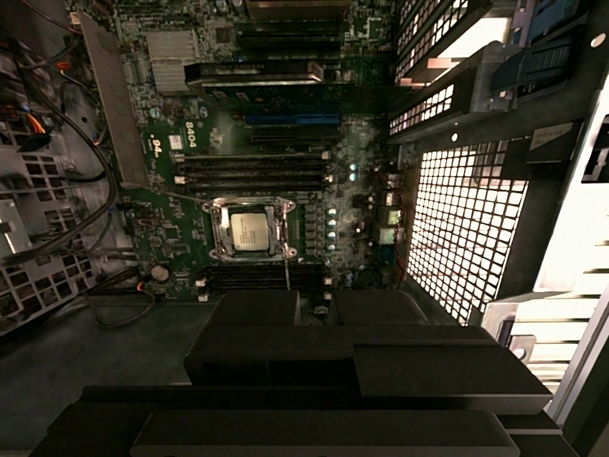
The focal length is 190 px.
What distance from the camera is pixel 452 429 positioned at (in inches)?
0.98

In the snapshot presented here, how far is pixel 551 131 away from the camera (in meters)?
0.069

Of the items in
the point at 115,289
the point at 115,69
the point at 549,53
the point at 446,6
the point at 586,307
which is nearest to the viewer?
the point at 549,53

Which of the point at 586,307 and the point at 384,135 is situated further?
the point at 586,307

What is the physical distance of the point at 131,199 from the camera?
214mm

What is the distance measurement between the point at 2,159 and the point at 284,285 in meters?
0.286

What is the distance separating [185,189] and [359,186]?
18.2 cm

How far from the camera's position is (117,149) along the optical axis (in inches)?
6.86

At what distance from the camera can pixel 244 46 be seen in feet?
0.559

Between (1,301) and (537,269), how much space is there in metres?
0.426

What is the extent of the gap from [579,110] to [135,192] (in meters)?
0.319

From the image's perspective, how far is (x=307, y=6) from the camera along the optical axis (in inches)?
6.14

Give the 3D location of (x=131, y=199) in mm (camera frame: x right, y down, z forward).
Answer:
(-192, -32, 214)

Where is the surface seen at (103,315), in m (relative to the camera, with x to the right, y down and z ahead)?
(-0.239, 0.103, 0.230)

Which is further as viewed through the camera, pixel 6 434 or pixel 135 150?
pixel 135 150

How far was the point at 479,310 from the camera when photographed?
11.2 centimetres

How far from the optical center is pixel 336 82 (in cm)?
12.5
